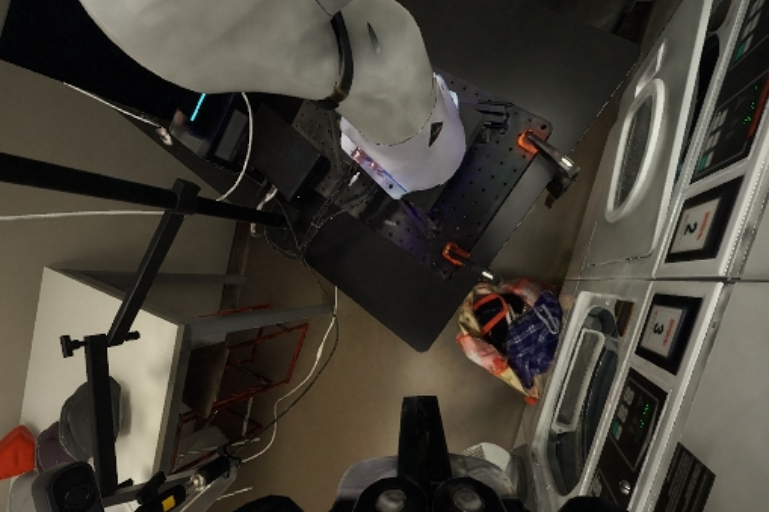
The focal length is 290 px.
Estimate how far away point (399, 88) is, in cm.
26.8
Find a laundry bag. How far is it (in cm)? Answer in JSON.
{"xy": [523, 284], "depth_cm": 138.2}
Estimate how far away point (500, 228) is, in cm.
50.3
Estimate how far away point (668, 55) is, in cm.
68.3
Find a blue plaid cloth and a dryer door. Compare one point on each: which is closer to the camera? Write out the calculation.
Blue plaid cloth: at (523, 342), depth: about 117.1 cm
Dryer door: at (645, 157), depth: about 67.8 cm
Comparison: 67.8 < 117.1
Closer: dryer door
